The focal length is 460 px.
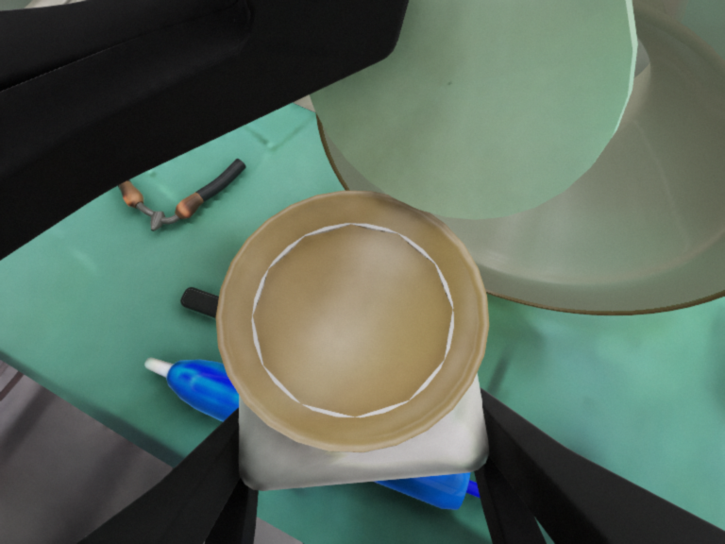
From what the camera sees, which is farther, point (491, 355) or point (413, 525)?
point (491, 355)

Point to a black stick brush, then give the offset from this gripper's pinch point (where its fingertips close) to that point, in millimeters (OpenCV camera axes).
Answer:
[205,304], offset (-89, -16, 151)

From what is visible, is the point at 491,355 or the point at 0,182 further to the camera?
the point at 491,355

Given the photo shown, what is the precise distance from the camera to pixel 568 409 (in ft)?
0.808

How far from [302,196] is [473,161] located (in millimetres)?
237

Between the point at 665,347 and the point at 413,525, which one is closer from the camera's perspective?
the point at 413,525

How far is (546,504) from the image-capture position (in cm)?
6.7

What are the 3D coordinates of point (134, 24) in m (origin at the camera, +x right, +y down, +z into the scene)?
(-0.021, -0.023, 0.042)

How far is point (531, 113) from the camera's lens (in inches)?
2.30

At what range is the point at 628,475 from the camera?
23.4cm

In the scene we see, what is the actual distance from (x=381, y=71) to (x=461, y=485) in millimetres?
196

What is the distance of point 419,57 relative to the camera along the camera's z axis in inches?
2.37

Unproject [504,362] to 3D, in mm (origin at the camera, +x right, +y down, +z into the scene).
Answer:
(79, 50, 256)

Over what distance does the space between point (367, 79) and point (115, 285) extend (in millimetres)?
257

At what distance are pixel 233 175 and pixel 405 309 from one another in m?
0.242

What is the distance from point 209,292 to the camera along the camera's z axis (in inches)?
10.70

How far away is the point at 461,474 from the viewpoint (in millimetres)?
211

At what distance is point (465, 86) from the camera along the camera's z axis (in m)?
0.060
